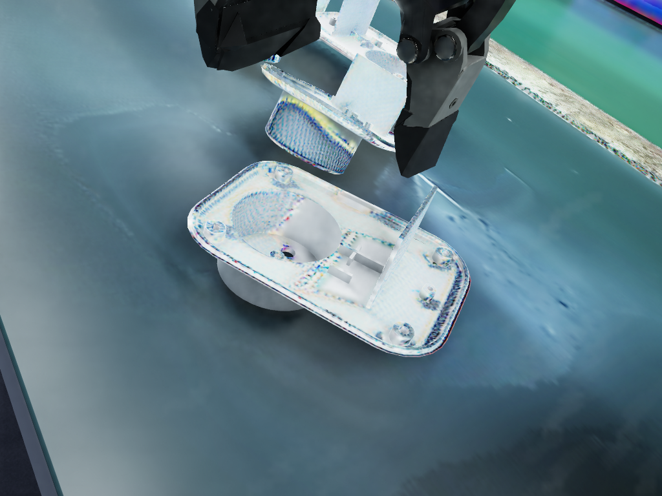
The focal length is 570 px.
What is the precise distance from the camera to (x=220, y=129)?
24.5 centimetres

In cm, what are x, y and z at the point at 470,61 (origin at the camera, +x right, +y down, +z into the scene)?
(4.5, -6.1, 18.5)

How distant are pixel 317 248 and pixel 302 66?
163mm

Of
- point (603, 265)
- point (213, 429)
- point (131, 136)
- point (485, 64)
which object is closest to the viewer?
point (213, 429)

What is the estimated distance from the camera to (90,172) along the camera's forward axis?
0.655ft

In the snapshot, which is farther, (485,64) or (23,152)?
(485,64)

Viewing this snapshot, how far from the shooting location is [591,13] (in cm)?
67.8

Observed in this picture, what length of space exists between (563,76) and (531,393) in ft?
1.149

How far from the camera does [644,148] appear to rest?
0.366 meters

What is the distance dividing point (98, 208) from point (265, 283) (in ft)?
0.238

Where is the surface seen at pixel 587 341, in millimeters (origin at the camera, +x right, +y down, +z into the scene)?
(93, 34, 207)

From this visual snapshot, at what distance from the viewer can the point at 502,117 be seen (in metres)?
0.345

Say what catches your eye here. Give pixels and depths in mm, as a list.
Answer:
- beige edge strip (527,75): 411 mm
- white housing (298,118): 217 mm

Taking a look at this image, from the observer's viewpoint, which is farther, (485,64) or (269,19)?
(485,64)

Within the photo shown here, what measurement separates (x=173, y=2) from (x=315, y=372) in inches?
10.52

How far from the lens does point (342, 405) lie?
15.6cm

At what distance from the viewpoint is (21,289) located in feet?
0.508

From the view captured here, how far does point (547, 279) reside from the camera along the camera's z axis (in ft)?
0.751
